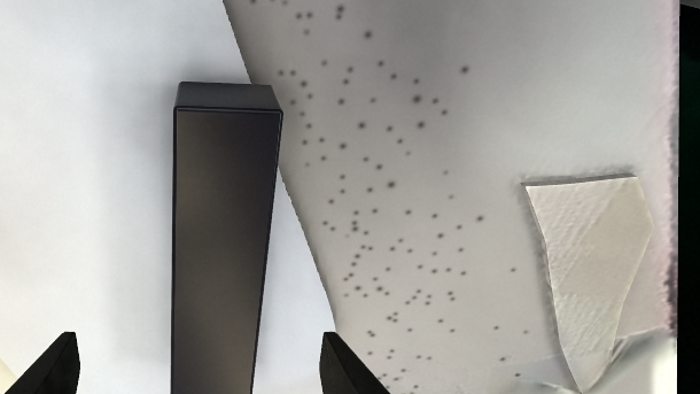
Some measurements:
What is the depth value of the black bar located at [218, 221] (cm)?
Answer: 14.7
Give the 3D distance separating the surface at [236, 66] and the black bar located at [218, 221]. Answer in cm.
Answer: 5.4
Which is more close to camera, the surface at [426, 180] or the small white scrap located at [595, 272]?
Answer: surface at [426, 180]
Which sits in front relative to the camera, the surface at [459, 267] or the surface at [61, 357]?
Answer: surface at [61, 357]
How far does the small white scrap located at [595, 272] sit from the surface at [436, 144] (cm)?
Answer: 9.9
